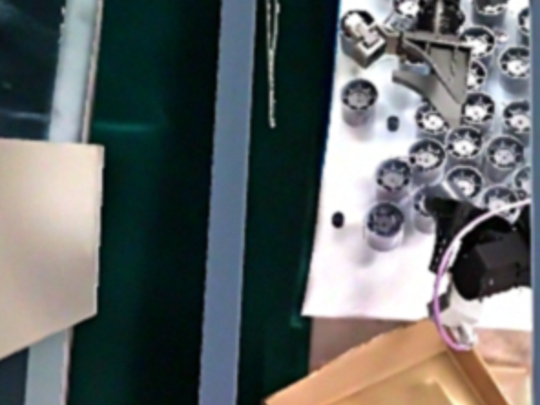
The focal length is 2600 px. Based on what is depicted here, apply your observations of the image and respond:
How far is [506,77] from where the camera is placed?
3.77 m

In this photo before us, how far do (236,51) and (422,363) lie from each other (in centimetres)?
129.0

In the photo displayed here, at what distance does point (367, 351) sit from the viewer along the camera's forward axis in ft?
11.48

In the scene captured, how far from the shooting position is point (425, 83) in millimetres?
3579

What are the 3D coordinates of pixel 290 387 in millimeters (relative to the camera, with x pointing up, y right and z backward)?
(-246, 28, -3456)

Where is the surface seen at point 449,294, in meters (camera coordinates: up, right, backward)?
(-0.117, 0.229, -3.311)

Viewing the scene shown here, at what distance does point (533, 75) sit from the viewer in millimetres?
2355

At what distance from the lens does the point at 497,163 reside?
3699 mm

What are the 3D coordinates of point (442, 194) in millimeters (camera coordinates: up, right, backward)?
(11, 225, -3401)

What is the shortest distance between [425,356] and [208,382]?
140.2cm

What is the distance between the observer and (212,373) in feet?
7.26

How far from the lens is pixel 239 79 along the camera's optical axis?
2.36 metres

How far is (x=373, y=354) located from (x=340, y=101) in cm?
42.3

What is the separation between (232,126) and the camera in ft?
7.65

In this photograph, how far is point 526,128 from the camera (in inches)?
146.84
